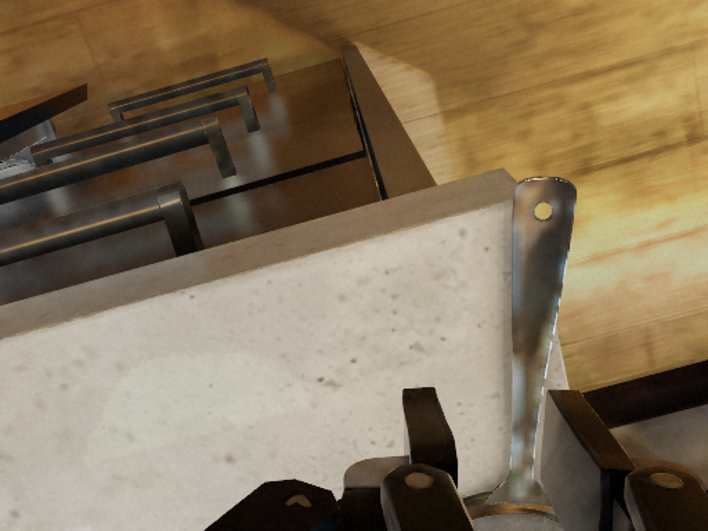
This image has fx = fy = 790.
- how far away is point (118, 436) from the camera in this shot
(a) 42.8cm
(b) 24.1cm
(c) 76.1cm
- b
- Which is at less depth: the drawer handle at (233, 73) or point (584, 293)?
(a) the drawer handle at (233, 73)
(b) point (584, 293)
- a
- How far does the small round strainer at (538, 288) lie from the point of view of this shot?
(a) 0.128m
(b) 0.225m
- b
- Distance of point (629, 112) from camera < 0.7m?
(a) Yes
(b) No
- b
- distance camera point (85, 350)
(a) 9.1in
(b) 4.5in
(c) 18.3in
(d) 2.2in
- a
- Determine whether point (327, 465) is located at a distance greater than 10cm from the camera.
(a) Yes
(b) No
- a
